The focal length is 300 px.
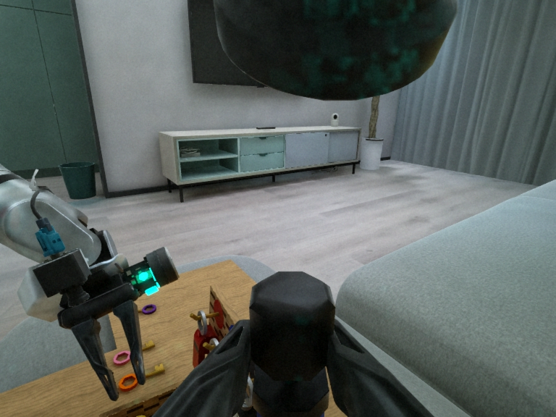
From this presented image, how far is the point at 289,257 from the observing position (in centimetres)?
150.6

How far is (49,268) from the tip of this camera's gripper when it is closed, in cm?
23.0

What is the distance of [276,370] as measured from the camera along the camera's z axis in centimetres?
8.3

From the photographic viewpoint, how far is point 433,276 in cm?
67.7

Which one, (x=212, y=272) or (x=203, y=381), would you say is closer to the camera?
(x=203, y=381)

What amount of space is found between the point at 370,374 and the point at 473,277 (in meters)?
0.741

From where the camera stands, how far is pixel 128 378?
0.380 metres

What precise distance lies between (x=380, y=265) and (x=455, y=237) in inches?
11.98

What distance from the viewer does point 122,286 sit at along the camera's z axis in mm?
317

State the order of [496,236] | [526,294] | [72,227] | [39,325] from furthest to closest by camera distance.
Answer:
[496,236] > [526,294] > [39,325] > [72,227]

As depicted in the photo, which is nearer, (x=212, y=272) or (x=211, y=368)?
(x=211, y=368)

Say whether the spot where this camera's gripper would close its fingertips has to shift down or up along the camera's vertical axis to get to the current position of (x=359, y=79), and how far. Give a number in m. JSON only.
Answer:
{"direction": "up", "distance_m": 0.045}

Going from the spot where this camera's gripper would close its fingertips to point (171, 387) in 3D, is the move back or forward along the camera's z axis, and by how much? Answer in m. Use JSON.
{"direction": "forward", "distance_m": 0.202}

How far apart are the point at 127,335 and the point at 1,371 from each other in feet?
1.079

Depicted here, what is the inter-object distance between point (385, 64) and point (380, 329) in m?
0.705

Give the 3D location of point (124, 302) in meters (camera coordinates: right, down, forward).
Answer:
(-0.158, 0.096, 0.312)

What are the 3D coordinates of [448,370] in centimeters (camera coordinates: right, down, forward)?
(29.7, 28.2, 52.8)

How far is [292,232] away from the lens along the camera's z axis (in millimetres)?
1794

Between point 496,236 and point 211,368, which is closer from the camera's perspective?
point 211,368

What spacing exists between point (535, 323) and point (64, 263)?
0.706 meters

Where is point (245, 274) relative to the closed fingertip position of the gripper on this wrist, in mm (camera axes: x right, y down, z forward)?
(-71, 97, 518)

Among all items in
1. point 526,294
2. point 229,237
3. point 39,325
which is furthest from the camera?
point 229,237

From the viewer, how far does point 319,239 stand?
170.5cm

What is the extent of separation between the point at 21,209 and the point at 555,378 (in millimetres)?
724

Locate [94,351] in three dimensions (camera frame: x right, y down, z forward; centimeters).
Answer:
(-17.4, 13.6, 28.8)

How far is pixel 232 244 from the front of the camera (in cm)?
163.4

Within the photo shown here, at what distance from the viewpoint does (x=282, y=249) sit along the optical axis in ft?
5.207
